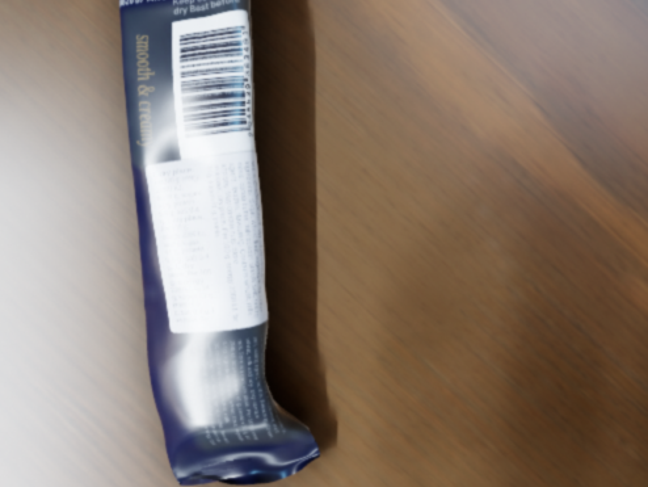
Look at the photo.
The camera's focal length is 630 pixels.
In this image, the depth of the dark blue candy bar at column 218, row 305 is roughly 0.149 metres.
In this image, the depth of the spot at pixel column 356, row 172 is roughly 0.171 metres.
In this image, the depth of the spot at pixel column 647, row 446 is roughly 0.171 metres.
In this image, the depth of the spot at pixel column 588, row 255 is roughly 0.171 metres.
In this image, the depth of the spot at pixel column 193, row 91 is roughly 0.149 metres.
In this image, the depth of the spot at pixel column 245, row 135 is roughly 0.150 metres.
